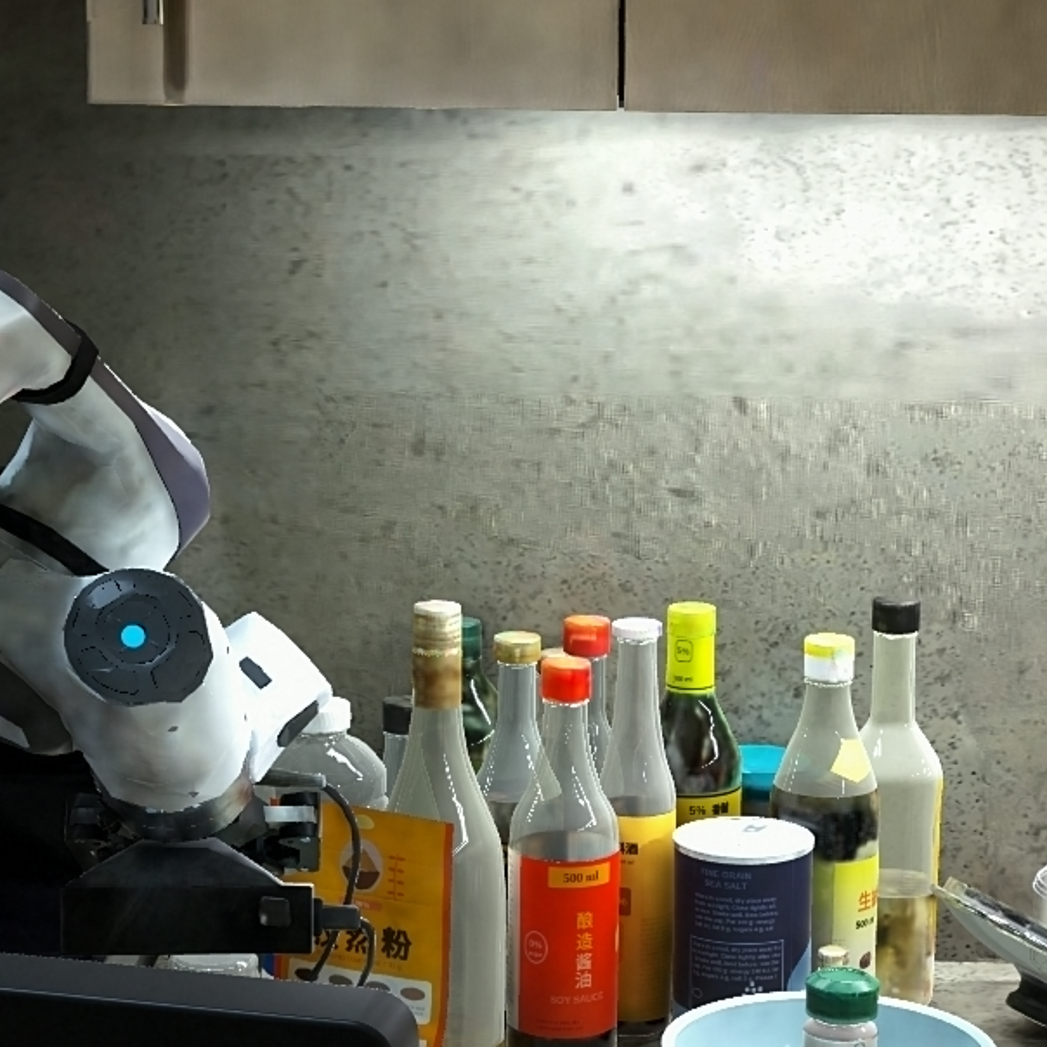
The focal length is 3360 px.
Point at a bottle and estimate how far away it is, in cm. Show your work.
Location: (550, 945)
Opposite edges: (508, 872), (618, 874)
Span in pixels = sqrt((618 - 508)^2 + (874 - 872)^2) = 110 px
True span: about 6.7 cm
Depth = focal length * true span / span in pixels = 3360 * 6.7 / 110 = 204.7 cm
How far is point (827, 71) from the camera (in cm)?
187.6
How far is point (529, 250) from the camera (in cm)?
218.9
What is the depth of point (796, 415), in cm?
219.8
